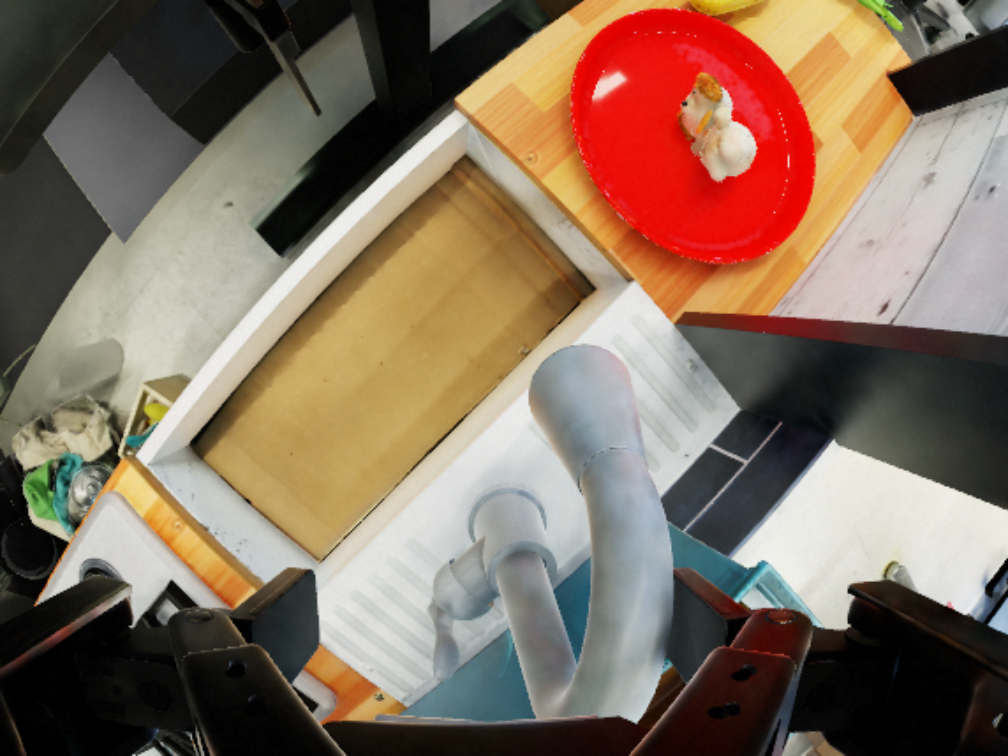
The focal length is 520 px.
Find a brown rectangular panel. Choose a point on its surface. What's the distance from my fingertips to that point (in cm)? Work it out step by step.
Where the fingertips would meet: pixel (488, 594), depth: about 12.9 cm
Brown rectangular panel: pixel (335, 404), depth: about 38.9 cm
Ahead = object depth - fingertip depth = 38.9 - 12.9 = 26.0 cm
Right of the fingertips: about -12.1 cm
Down from the fingertips: about -3.7 cm
Total distance = sqrt(ahead^2 + right^2 + down^2) = sqrt(26.0^2 + (-12.1)^2 + (-3.7)^2) = 28.9 cm
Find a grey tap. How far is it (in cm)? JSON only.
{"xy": [594, 404], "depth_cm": 14.9}
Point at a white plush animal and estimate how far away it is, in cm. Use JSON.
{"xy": [728, 141], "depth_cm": 25.0}
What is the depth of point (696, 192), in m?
0.30
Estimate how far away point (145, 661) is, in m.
0.06
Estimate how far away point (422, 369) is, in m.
0.40
